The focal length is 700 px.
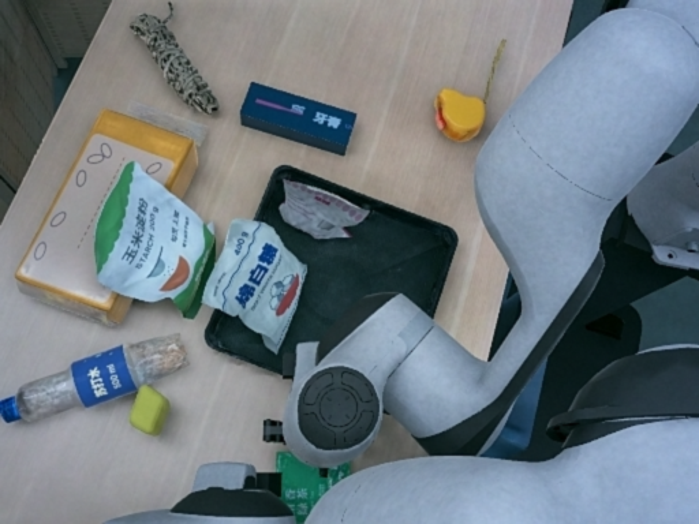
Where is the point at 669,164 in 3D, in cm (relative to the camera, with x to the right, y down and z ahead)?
(45.0, -13.7, 99.0)

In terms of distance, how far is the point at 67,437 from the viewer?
889 millimetres

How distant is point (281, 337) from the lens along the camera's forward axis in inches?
36.67

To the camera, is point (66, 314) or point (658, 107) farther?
point (66, 314)

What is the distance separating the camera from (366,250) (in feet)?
3.295

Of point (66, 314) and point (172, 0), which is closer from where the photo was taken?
point (66, 314)

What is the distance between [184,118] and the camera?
40.80 inches

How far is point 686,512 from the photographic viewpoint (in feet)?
1.015

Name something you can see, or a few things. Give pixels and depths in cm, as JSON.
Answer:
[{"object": "yellow sponge", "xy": [148, 400], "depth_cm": 84.6}, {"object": "dark blue box", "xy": [277, 108], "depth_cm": 101.6}, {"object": "clear bottle", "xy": [81, 382], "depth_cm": 85.2}, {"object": "white blue sugar bag", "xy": [264, 283], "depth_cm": 86.7}, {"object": "yellow tape measure", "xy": [464, 120], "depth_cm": 104.8}]

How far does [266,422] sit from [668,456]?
56.5 centimetres

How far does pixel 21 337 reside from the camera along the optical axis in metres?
0.918

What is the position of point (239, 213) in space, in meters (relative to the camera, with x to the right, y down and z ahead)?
(-0.156, -0.069, 1.003)

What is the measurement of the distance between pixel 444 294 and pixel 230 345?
0.308 m

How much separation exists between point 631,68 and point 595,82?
0.023 m

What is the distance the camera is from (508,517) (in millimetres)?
318

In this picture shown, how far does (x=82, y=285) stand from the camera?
87.0cm

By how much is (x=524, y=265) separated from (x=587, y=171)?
0.299ft
